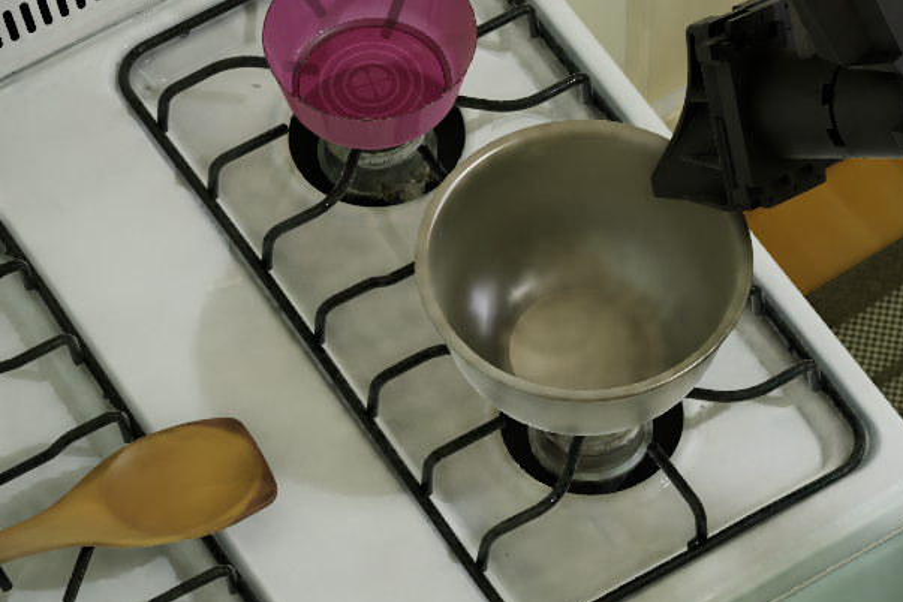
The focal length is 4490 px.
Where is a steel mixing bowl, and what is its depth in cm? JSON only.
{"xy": [541, 237], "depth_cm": 244.3}
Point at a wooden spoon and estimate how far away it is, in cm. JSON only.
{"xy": [166, 493], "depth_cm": 239.0}
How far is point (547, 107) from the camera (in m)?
2.60
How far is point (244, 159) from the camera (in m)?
2.58
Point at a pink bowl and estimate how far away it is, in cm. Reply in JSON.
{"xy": [339, 3], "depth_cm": 255.6}
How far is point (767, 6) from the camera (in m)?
2.32
